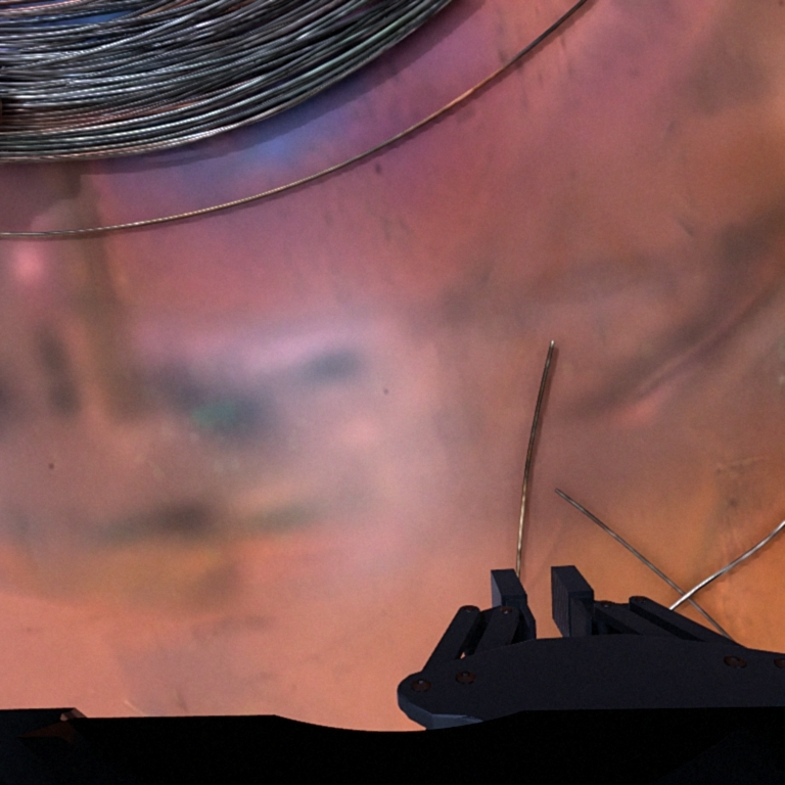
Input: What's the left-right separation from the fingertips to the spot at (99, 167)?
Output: left: 6.5 inches
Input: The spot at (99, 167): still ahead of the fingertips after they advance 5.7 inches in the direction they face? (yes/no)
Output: no
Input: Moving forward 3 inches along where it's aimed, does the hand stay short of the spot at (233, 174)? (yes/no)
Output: no
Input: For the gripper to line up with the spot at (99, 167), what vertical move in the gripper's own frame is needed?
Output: up: 6.0 inches
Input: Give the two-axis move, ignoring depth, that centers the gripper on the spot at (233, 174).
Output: left: 4.4 inches, then up: 5.9 inches
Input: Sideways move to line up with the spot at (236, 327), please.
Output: left: 4.4 inches
